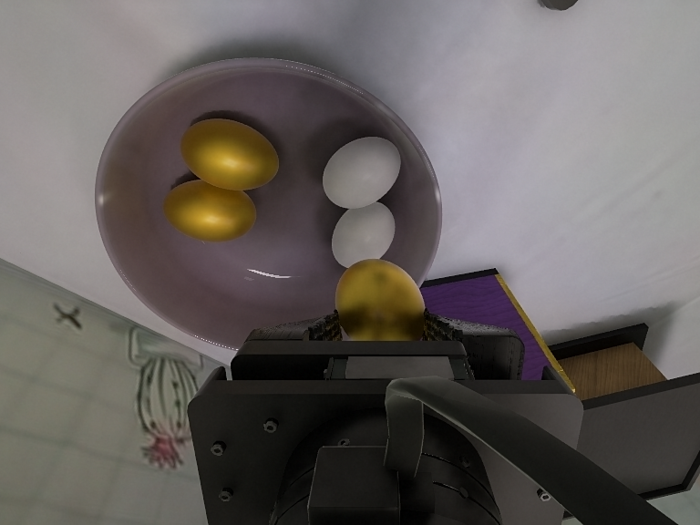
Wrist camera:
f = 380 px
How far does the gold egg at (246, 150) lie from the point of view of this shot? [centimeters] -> 24.1
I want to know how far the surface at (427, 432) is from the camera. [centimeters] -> 9.1
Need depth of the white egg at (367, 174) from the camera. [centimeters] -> 24.9
